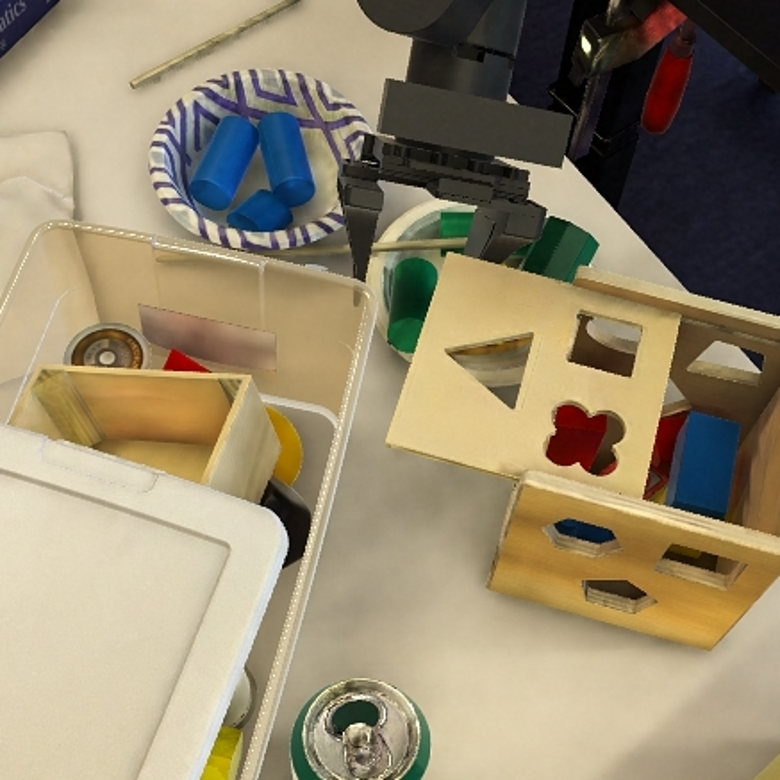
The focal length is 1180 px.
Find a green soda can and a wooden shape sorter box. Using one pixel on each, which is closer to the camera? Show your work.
Green soda can: pixel (382, 730), depth ≈ 54.2 cm
Wooden shape sorter box: pixel (489, 304), depth ≈ 63.1 cm
Compare the depths: 54.2 < 63.1
Answer: green soda can
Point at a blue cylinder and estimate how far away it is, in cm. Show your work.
Pixel: (209, 191)
Edge pixels: (204, 205), (245, 119)
Size in the image = √((245 − 204)² + (205 − 119)²) = 95 px
Actual size ≈ 6.5 cm
Distance from the camera = focal length × actual size ÷ size in the image = 1180 × 6.5 ÷ 95 = 80.7 cm
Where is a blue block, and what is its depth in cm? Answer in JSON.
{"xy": [700, 461], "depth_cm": 66.4}
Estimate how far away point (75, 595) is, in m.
0.553
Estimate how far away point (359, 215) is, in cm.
64.4
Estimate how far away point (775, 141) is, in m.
1.867
